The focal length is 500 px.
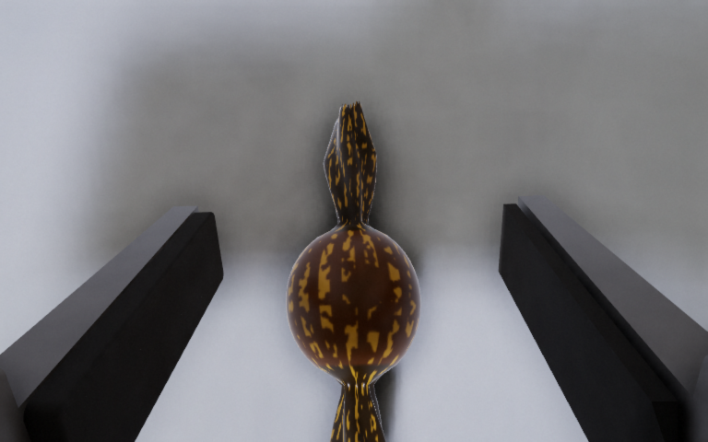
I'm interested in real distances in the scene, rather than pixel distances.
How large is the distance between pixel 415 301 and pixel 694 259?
0.063 metres

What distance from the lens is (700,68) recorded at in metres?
0.117

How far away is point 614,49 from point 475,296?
0.070 m

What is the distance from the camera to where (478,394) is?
9.7 cm

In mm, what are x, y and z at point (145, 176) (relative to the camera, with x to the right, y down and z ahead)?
(-48, -10, 114)

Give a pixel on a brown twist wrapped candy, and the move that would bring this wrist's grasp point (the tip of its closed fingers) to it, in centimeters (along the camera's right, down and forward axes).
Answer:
(351, 319), offset (-0.1, 1.2, -0.4)

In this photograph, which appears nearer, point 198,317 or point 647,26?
point 198,317

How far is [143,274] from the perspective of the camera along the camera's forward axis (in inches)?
2.40

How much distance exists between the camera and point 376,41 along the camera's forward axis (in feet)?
0.401

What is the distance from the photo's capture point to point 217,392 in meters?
0.099

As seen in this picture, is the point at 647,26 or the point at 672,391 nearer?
the point at 672,391

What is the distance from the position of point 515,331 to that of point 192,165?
79 mm

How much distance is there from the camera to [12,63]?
124 millimetres

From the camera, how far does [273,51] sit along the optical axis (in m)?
0.123

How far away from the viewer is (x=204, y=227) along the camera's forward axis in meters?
0.076

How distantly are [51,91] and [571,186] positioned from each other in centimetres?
12.5

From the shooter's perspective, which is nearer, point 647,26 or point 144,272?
point 144,272

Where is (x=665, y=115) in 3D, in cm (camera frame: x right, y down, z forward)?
(7.1, -2.4, 11.3)
